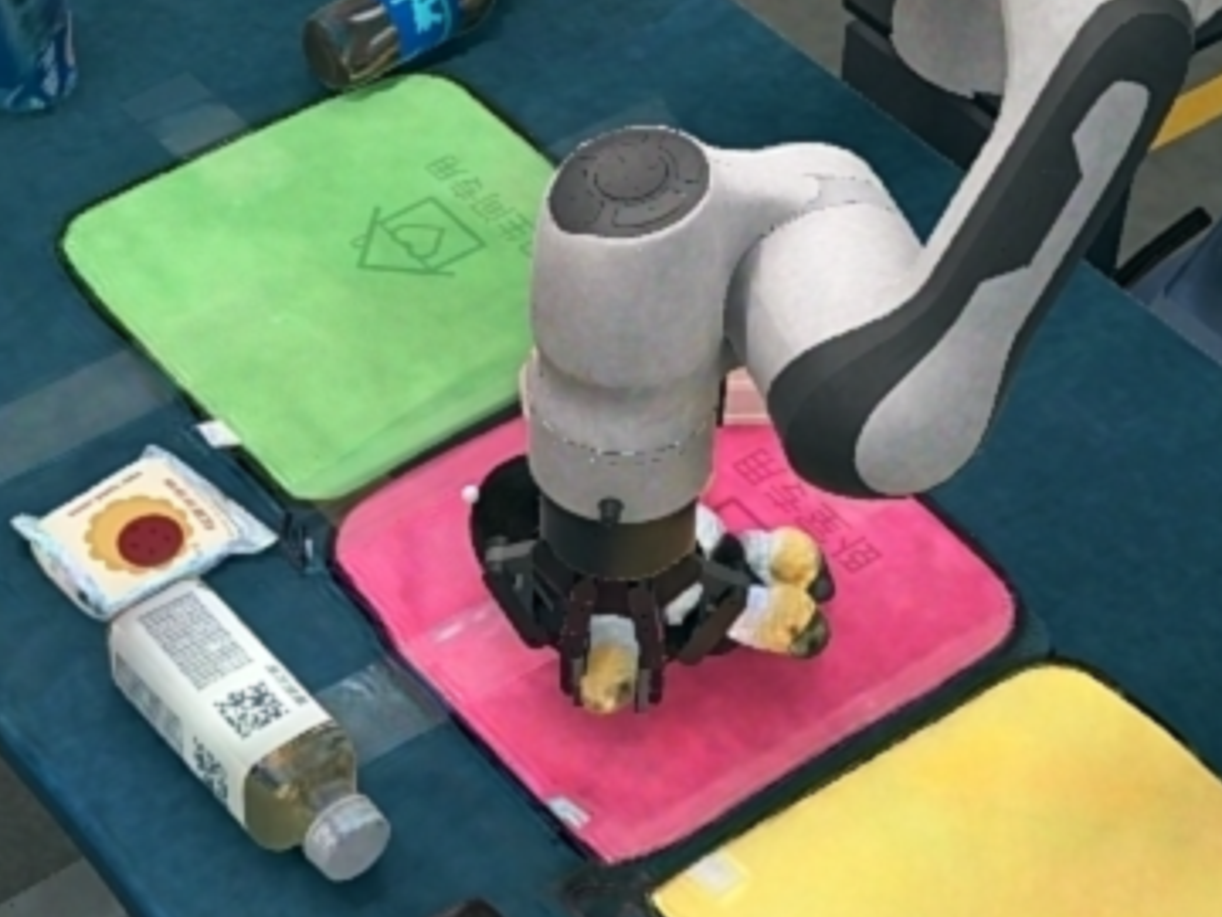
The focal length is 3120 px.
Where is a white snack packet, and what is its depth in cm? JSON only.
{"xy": [120, 548], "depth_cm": 168.4}
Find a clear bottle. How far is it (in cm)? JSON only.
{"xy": [195, 697], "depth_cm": 155.4}
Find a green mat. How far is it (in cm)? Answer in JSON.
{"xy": [402, 273], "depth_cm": 185.9}
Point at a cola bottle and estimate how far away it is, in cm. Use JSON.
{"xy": [392, 22], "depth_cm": 196.5}
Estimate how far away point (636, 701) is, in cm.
158.1
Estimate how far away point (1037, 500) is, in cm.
171.3
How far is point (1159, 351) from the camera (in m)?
1.795
